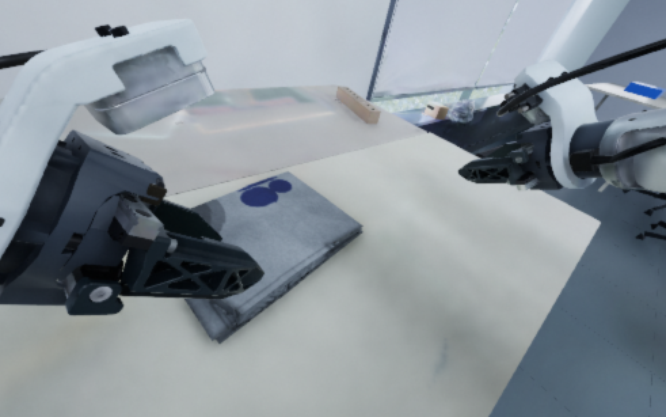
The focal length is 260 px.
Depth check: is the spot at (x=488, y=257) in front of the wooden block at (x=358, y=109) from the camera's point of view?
yes
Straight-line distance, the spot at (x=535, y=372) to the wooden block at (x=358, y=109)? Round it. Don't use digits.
one hundred twenty-three centimetres
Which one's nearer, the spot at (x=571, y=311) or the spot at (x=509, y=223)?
the spot at (x=509, y=223)
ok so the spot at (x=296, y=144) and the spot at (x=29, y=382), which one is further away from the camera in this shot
the spot at (x=296, y=144)
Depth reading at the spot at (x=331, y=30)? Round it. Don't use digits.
ninety-eight centimetres
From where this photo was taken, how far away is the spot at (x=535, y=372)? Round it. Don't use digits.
one hundred five centimetres
